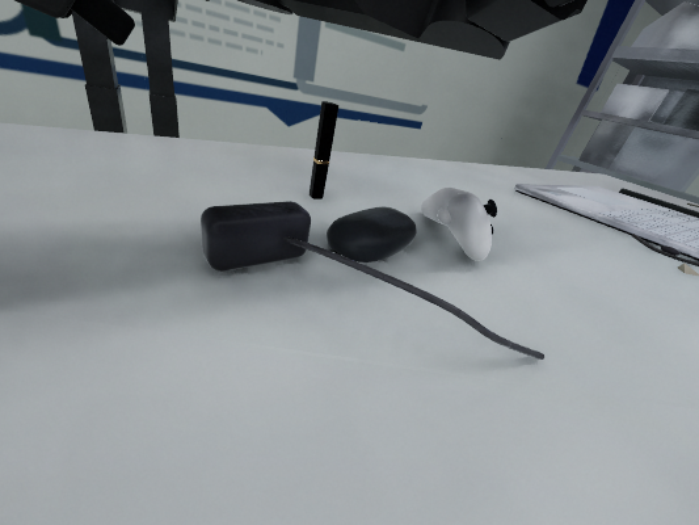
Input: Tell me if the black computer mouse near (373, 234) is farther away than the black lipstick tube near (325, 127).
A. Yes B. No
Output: B
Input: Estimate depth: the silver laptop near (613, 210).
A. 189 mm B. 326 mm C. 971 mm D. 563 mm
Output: D
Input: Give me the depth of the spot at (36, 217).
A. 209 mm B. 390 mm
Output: A
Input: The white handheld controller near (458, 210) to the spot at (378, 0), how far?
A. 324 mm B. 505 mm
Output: A
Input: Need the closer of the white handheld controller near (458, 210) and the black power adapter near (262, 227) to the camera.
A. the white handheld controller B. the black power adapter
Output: B
